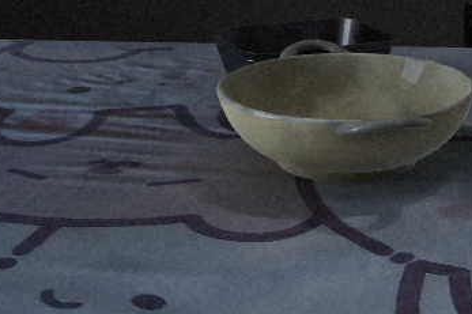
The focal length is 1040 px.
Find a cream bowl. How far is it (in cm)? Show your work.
Pixel: (359, 116)
Edges: (216, 91), (452, 135)
Apparent span = sqrt((452 - 216)^2 + (135 - 91)^2) = 240 px
Actual span: about 16.1 cm
Distance from the camera = focal length * actual span / apparent span = 1040 * 16.1 / 240 = 69.8 cm
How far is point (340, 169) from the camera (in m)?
0.656
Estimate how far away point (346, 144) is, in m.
0.635
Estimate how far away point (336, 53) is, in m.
0.794
